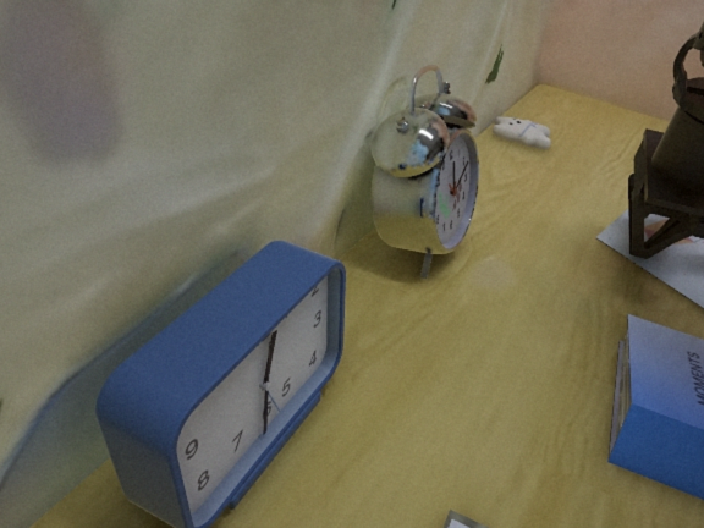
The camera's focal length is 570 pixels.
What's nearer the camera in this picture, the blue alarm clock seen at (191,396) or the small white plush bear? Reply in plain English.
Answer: The blue alarm clock.
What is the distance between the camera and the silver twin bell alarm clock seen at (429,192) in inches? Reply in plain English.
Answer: Maybe 16.7 in.
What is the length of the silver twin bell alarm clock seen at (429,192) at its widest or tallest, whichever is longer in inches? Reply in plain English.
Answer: About 6.6 in.
